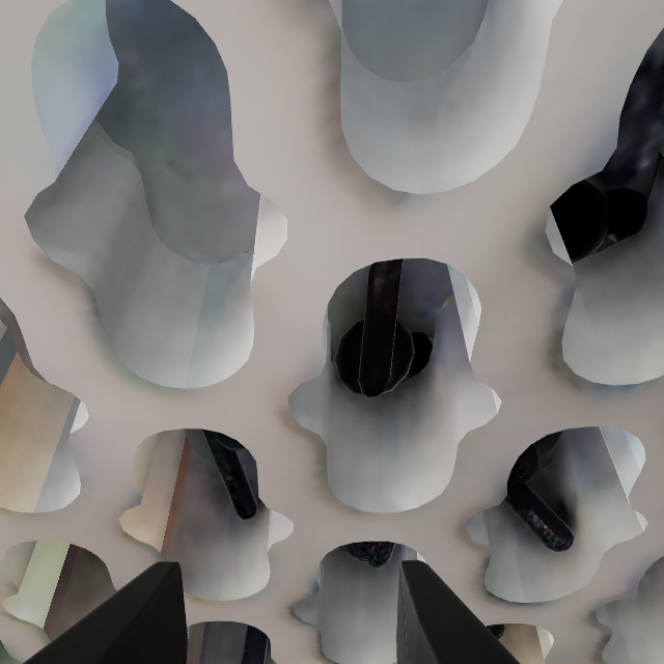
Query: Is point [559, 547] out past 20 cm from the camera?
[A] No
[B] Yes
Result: [A] No
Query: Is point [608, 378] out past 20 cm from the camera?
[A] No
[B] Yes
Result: [A] No
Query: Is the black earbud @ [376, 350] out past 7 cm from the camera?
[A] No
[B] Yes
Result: [B] Yes
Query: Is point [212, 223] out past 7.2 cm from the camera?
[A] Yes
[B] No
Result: [A] Yes
